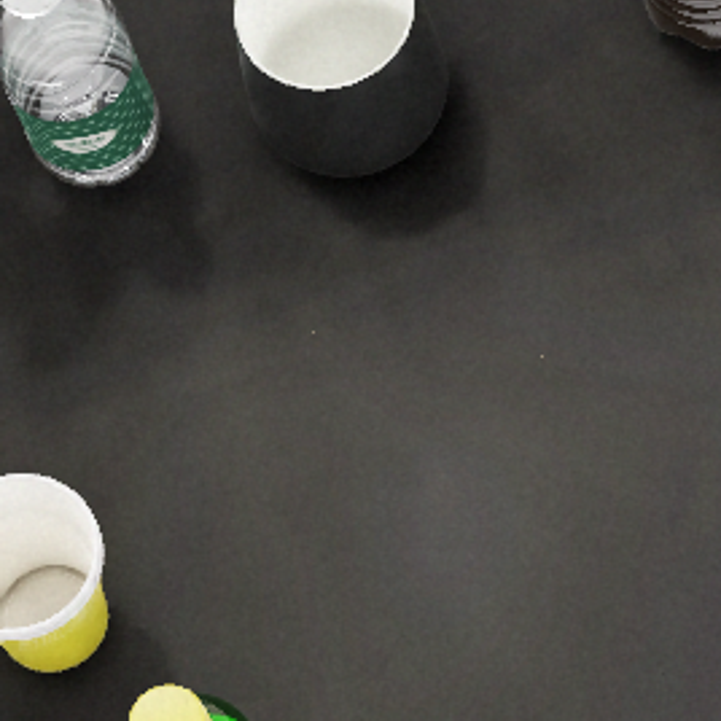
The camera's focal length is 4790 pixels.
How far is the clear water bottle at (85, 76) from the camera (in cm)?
215.7
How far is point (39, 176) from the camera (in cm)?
223.6
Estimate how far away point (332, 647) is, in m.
2.138
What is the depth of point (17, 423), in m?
2.187
